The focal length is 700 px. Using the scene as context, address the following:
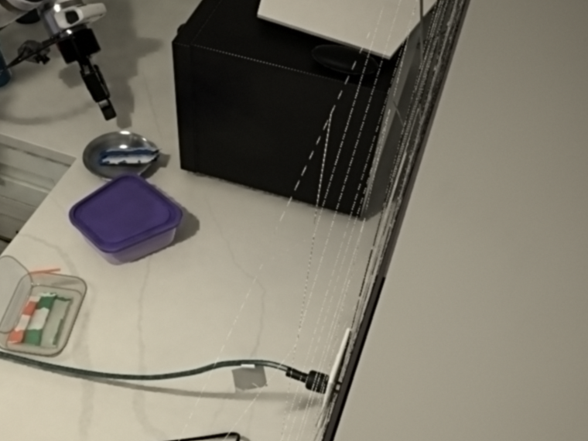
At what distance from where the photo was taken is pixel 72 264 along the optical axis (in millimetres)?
1227

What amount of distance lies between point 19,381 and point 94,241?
25.5 centimetres

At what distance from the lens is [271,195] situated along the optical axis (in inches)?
53.90

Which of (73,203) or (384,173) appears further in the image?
(384,173)

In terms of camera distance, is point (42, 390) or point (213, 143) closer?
point (42, 390)

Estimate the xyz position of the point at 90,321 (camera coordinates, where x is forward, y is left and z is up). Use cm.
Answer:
(115.5, 34.0, -16.9)

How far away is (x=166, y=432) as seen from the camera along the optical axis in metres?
1.043

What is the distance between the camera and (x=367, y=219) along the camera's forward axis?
1348 millimetres

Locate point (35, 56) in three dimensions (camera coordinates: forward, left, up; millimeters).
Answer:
(1317, 492, 312)

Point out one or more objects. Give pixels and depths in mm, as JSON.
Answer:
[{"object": "clear plastic container", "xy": [34, 310], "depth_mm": 1130}]

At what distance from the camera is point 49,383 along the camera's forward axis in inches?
42.43

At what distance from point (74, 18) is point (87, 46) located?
2.40 inches

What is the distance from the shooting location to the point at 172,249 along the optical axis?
1265 mm

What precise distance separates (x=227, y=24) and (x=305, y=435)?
0.678 metres

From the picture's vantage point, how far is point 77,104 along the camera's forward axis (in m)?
1.498

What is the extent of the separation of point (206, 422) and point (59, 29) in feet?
2.561

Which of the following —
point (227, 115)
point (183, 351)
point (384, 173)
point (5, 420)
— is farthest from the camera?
point (384, 173)

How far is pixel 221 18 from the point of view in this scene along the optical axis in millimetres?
1183
